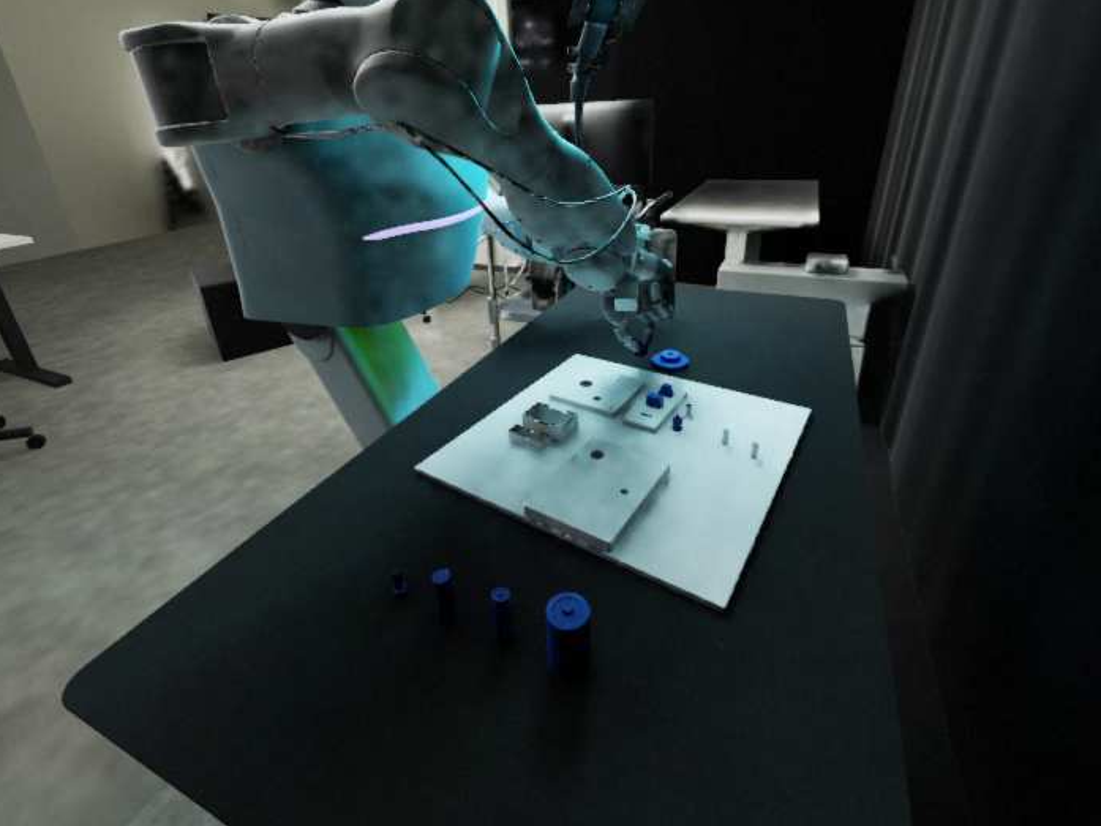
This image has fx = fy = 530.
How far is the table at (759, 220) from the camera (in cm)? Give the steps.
Real span ≈ 59.9 cm
Edge pixels: (660, 220), (819, 220)
Span in the image = 819 - 660 = 159 px
Distance = focal length × real span / span in the image = 530 × 59.9 / 159 = 199.7 cm
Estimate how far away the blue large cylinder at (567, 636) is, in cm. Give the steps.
Real span ≈ 6.6 cm
Edge pixels: (567, 592), (567, 681)
Span in the image = 681 - 592 = 89 px
Distance = focal length × real span / span in the image = 530 × 6.6 / 89 = 39.3 cm
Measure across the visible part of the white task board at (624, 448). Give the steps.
Real span ≈ 38.0 cm
Edge pixels: (510, 399), (768, 511)
Span in the image = √((768 - 510)² + (511 - 399)²) = 281 px
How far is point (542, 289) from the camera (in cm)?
231.5
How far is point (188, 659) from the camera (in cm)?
44.2
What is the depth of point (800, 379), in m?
0.83
